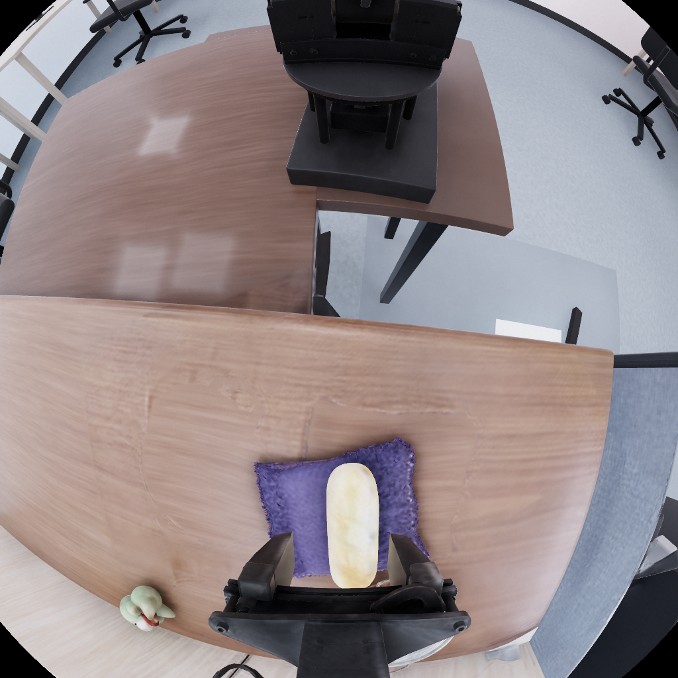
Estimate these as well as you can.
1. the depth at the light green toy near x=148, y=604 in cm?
16.1 cm.
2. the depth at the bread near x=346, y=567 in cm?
15.9 cm.
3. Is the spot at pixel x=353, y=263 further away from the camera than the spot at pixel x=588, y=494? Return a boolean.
True
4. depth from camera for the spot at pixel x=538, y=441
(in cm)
19.7 cm.
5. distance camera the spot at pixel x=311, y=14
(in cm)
9.4 cm.
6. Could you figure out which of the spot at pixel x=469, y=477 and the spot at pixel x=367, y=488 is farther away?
The spot at pixel x=469, y=477.
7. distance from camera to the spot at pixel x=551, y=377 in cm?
20.0 cm.
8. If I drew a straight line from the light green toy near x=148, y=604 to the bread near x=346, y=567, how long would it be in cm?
20.2 cm.
